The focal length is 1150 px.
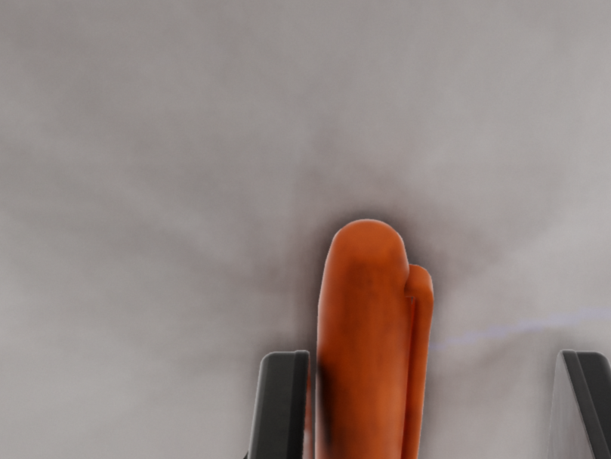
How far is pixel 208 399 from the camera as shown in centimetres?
16.8

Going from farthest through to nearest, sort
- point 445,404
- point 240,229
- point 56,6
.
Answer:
point 445,404, point 240,229, point 56,6

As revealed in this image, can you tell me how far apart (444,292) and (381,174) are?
0.072 ft

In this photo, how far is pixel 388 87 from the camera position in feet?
0.44

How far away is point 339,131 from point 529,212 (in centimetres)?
2.7

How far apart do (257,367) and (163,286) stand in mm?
20

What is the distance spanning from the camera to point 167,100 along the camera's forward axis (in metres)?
0.14

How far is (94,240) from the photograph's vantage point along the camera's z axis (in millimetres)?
149

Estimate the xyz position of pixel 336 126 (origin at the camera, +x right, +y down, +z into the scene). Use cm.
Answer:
(0.4, -1.2, 13.8)

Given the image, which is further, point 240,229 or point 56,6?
point 240,229

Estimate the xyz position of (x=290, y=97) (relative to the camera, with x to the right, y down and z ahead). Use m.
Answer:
(-0.002, -0.016, 0.135)

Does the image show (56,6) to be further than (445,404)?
No

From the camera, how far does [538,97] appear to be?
13.5 cm

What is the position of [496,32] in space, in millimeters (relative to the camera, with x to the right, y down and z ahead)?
(22, -22, 129)

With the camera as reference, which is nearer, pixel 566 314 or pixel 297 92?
pixel 297 92

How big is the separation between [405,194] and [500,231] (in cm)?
1.4

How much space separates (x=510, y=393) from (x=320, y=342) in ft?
0.12

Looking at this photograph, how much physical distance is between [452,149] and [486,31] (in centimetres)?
1.7

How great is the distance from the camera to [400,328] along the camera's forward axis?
143mm

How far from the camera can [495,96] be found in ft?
0.44

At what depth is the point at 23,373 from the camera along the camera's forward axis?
0.541 feet

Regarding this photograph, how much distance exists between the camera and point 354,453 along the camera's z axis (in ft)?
0.51

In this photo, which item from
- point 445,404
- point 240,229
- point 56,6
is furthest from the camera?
point 445,404
